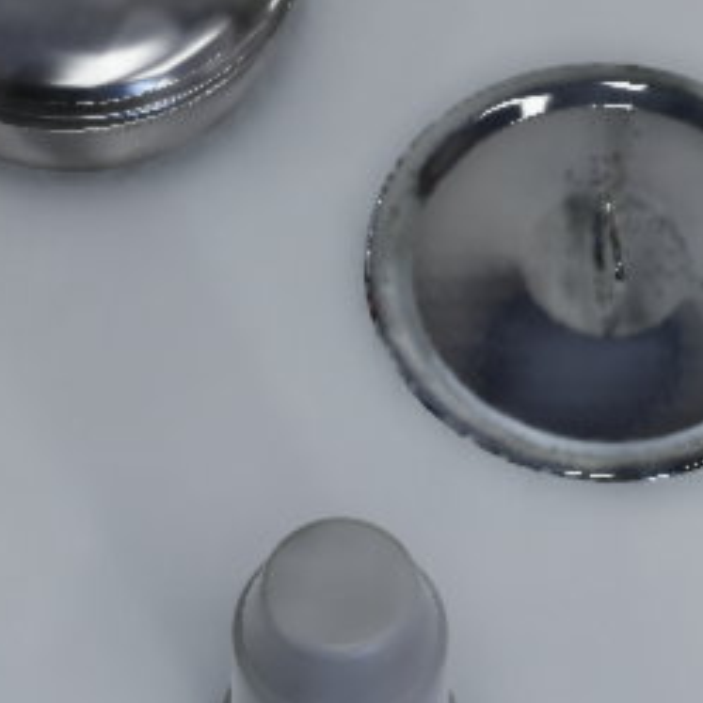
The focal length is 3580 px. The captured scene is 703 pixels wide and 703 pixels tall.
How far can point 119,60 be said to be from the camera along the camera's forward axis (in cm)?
73.1

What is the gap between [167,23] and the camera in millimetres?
734

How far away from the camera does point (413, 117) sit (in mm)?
763

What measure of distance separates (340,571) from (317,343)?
0.367 ft

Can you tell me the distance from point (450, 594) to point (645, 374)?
2.47 inches

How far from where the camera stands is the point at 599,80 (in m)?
0.763

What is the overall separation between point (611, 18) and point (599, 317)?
3.00 inches

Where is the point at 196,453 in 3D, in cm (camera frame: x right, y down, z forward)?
(-3.1, 2.1, 72.5)

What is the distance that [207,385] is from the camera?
2.402 feet

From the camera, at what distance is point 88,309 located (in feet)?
2.429

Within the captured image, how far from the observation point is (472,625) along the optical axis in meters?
0.707

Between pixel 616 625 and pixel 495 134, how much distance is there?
11.5 cm

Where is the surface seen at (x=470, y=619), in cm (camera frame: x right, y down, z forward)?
(2.3, 5.3, 70.7)

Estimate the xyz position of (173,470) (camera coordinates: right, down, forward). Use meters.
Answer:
(-0.036, 0.024, 0.723)

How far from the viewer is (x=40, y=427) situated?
72.7cm

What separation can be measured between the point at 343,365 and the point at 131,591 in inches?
2.60

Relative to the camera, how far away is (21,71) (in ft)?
2.397
